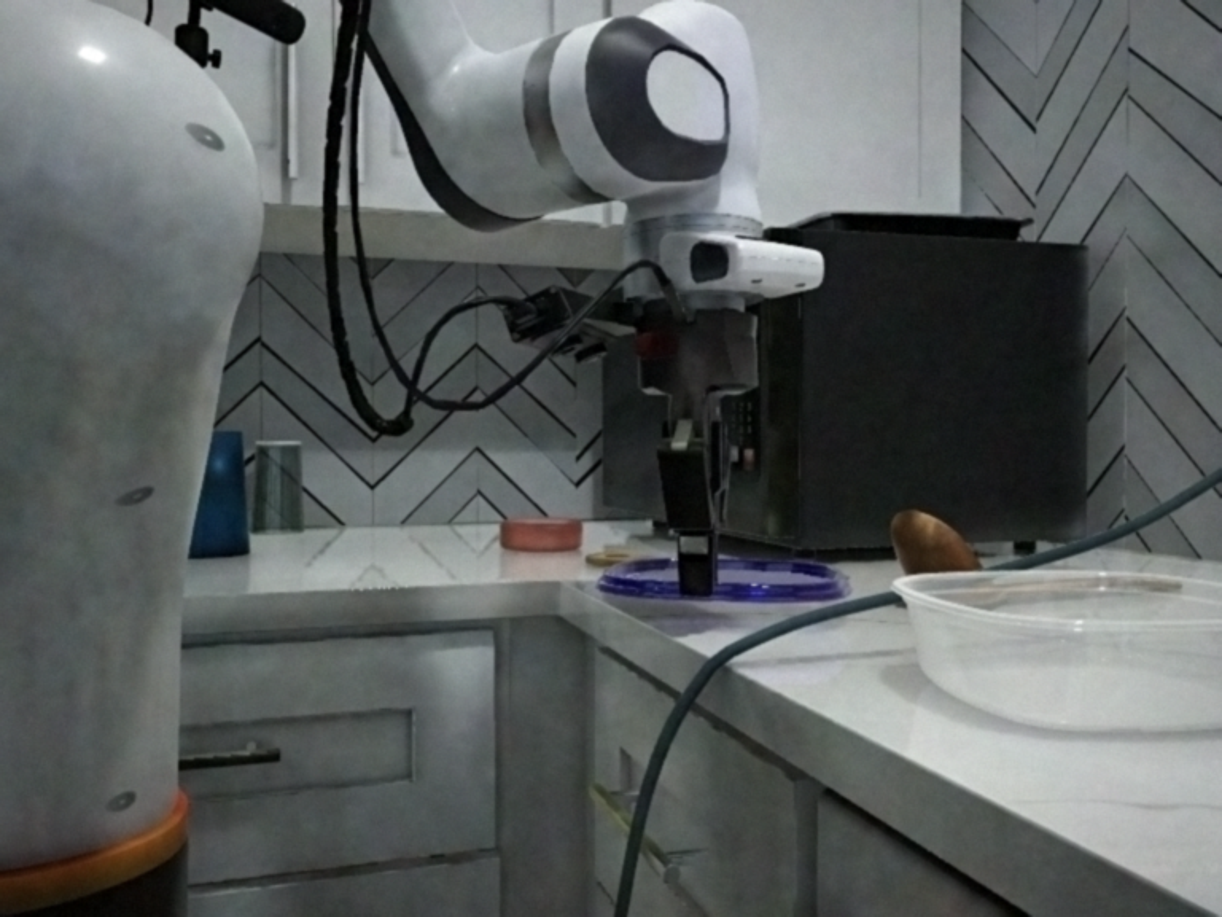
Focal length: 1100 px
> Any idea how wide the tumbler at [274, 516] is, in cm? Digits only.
6.0
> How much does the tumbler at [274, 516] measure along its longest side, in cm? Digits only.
11.8
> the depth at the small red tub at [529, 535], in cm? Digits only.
117.2
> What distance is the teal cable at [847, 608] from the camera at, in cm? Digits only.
60.0
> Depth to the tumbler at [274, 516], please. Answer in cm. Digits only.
139.7
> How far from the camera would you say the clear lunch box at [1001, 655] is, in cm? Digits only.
46.0
